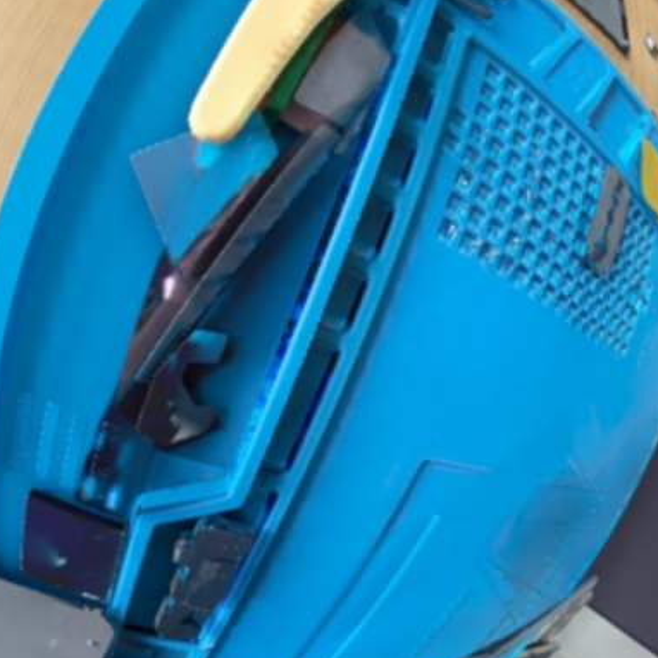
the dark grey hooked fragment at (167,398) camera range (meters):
0.083
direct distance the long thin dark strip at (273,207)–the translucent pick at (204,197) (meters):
0.015
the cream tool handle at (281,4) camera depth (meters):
0.067
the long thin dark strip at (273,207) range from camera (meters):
0.081
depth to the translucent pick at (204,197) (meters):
0.077
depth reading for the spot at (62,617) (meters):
0.079
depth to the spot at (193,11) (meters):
0.070
